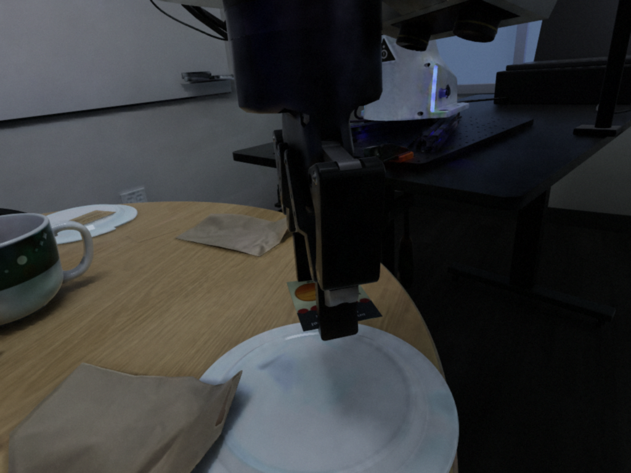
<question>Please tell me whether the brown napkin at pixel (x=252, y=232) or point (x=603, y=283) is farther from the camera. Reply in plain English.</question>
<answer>Point (x=603, y=283) is further away.</answer>
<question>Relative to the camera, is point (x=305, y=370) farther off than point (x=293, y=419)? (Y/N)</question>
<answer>Y.</answer>
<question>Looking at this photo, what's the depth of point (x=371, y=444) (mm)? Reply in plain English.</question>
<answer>232 millimeters, roughly.</answer>
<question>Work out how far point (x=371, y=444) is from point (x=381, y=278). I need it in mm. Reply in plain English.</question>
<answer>Around 220 millimeters.</answer>
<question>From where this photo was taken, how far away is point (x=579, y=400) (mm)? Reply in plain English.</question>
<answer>1152 millimeters or so.</answer>
